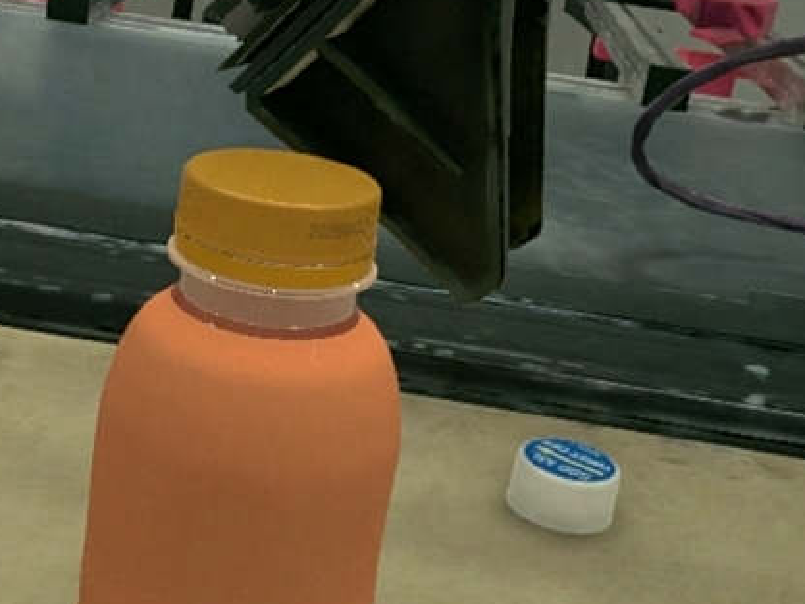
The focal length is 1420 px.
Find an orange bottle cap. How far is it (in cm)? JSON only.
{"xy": [260, 220], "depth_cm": 26.2}
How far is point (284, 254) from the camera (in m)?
0.26
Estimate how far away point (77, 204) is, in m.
0.62
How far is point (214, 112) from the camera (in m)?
0.81
